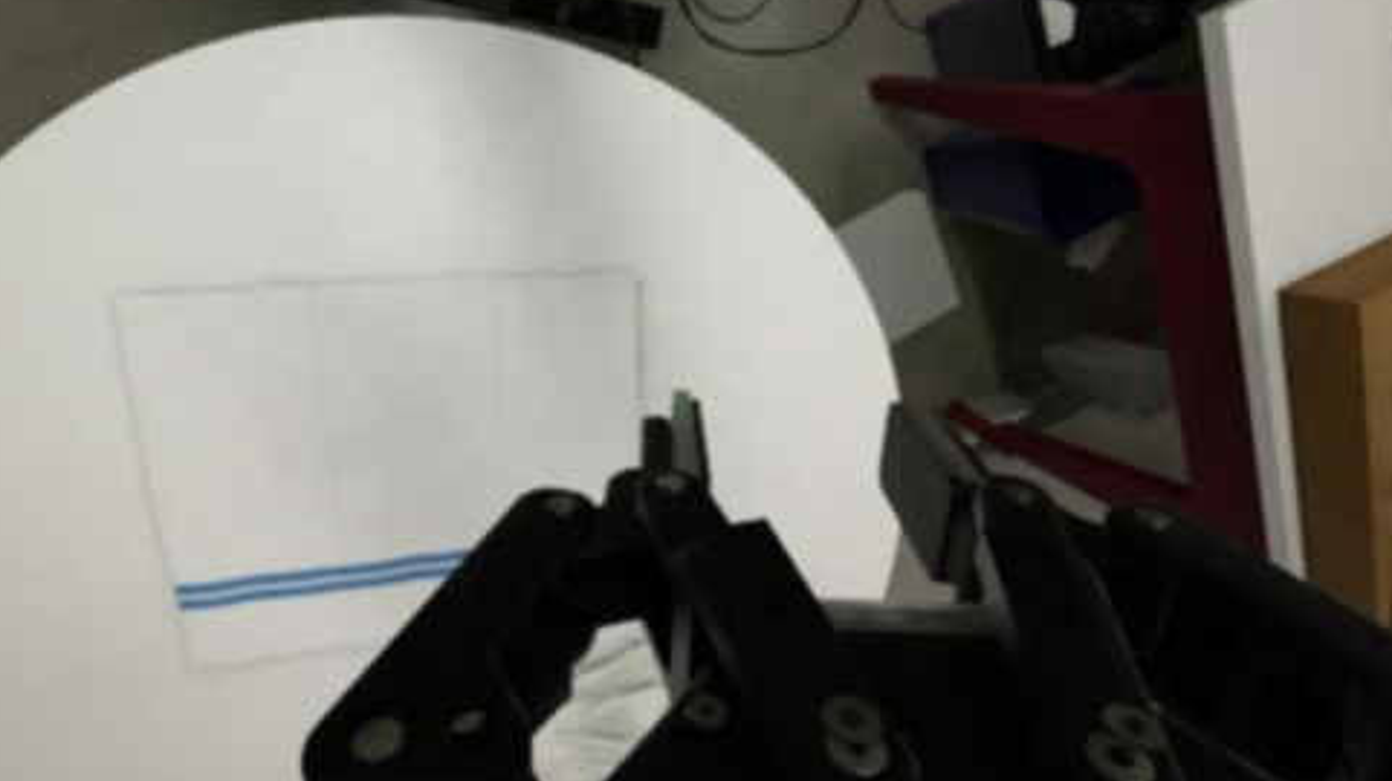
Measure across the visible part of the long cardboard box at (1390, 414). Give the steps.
Real size ~ 43.4 cm
Endpoints: (1390, 234), (1390, 613)
Size in the image = 613 - 234 = 379 px
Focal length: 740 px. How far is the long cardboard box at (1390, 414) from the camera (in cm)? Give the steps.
Depth = focal length * real size / size in the image = 740 * 43.4 / 379 = 84.7 cm
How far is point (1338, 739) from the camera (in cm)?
10.1
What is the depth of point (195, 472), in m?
0.602
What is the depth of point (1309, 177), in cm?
77.1
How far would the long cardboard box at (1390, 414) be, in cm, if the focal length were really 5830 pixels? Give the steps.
Depth = focal length * real size / size in the image = 5830 * 43.4 / 379 = 667.6 cm
